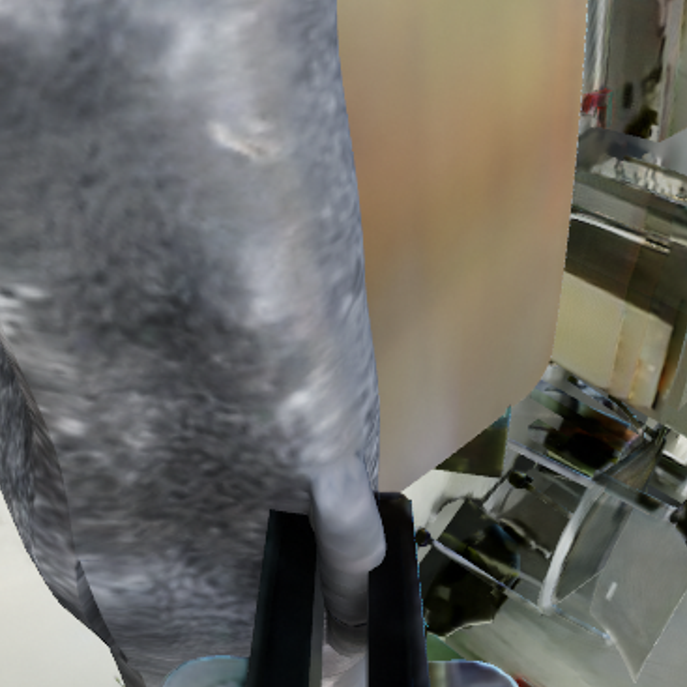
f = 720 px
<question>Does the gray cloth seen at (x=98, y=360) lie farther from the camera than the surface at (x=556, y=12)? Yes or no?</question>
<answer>no</answer>
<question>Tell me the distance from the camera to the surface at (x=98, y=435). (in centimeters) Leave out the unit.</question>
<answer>9.4</answer>
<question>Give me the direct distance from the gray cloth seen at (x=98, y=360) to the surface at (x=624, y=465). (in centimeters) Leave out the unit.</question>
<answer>183.9</answer>
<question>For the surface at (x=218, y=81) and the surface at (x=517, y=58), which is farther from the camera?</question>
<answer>surface at (x=517, y=58)</answer>
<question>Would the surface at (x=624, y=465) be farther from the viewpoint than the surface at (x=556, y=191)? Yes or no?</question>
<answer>yes</answer>
